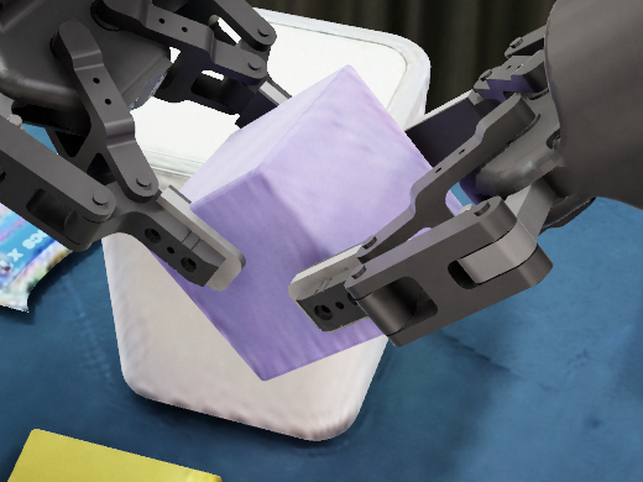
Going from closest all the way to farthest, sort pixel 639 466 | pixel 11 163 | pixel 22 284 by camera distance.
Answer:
pixel 11 163, pixel 639 466, pixel 22 284

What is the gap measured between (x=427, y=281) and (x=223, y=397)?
1.094ft

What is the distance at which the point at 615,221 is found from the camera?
85.9cm

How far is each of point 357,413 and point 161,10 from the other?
0.28 metres

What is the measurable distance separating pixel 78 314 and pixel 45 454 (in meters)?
0.12

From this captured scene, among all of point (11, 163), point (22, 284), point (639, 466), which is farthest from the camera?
point (22, 284)

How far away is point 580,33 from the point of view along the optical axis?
0.39 meters

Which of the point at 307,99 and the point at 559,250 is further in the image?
the point at 559,250

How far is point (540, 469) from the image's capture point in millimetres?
715

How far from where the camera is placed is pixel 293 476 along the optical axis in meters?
0.71

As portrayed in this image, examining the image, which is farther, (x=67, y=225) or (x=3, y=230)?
(x=3, y=230)

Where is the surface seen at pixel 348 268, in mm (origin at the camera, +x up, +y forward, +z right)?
(-9, 444, 8)

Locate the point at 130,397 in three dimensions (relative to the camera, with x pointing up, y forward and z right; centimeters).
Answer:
(-8.2, 74.7, -10.0)

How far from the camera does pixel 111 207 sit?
0.47 metres

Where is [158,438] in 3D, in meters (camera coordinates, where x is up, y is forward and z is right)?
(-0.101, 0.727, -0.083)

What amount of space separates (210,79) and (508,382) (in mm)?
291

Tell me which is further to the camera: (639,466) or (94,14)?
(639,466)

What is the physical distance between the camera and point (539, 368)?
0.77 meters

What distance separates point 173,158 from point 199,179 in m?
0.12

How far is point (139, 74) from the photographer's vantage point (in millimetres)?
506

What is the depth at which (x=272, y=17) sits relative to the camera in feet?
2.35

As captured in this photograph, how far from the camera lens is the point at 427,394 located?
0.75 meters

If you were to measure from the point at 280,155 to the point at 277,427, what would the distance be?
28.0 cm
